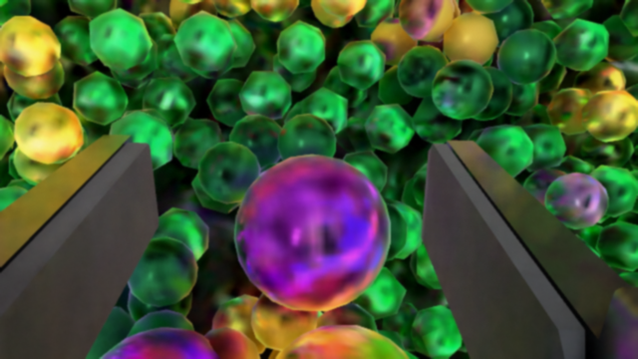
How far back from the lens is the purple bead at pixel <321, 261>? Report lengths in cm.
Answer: The distance between the lens and the purple bead at pixel <321, 261> is 8.2cm.
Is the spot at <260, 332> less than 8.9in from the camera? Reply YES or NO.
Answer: YES
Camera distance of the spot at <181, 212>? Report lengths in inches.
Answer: In this image, the depth of the spot at <181, 212> is roughly 4.3in.
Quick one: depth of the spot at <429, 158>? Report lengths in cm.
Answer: The camera sees the spot at <429, 158> at a depth of 7.5cm.
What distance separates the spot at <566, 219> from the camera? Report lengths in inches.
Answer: The distance from the camera to the spot at <566, 219> is 4.7in.
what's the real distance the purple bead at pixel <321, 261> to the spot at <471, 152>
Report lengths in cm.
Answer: The vector from the purple bead at pixel <321, 261> to the spot at <471, 152> has a length of 2.9cm.
